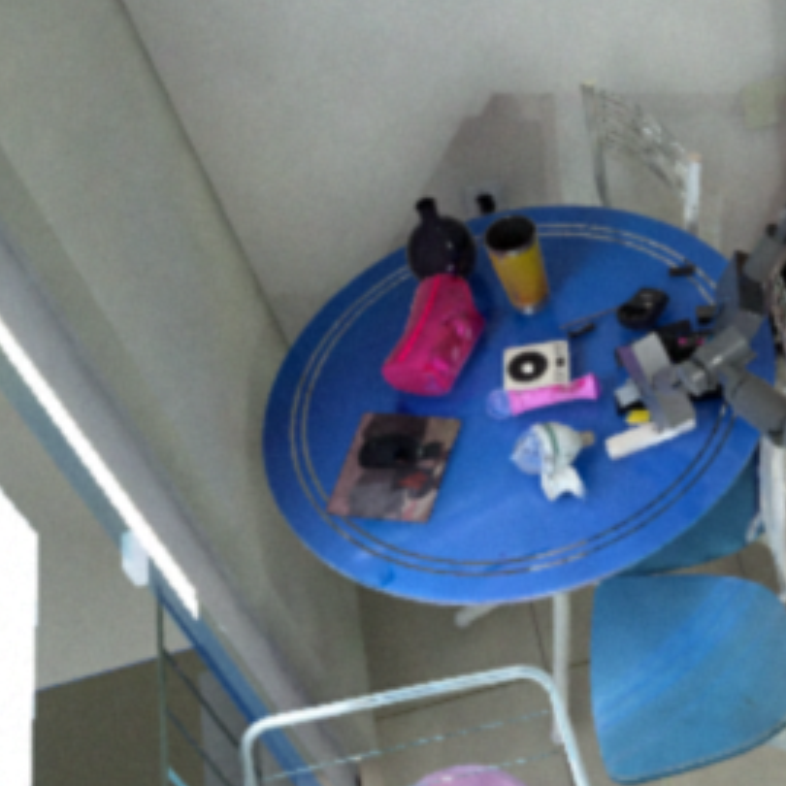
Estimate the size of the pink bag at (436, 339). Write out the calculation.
Physical span ≈ 21.6 cm
Opposite edges: (413, 392), (463, 280)
Span in pixels = √((463 − 413)² + (392 − 280)²) = 123 px
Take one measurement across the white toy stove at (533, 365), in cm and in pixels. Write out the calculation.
Physical span ≈ 11.0 cm
Opposite edges: (504, 365), (567, 365)
Span in pixels = 567 − 504 = 63 px
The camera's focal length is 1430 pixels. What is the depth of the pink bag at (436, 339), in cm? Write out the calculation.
Depth = focal length × physical span ÷ span in pixels = 1430 × 21.6 ÷ 123 = 251.1 cm
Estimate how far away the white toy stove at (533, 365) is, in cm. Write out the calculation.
Depth = focal length × physical span ÷ span in pixels = 1430 × 11.0 ÷ 63 = 249.7 cm
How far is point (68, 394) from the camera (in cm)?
186.8
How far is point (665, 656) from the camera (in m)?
2.422
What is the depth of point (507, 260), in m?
2.416
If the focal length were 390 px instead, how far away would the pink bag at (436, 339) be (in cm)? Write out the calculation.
Depth = focal length × physical span ÷ span in pixels = 390 × 21.6 ÷ 123 = 68.5 cm
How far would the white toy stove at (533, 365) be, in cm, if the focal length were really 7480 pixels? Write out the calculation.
Depth = focal length × physical span ÷ span in pixels = 7480 × 11.0 ÷ 63 = 1306.0 cm
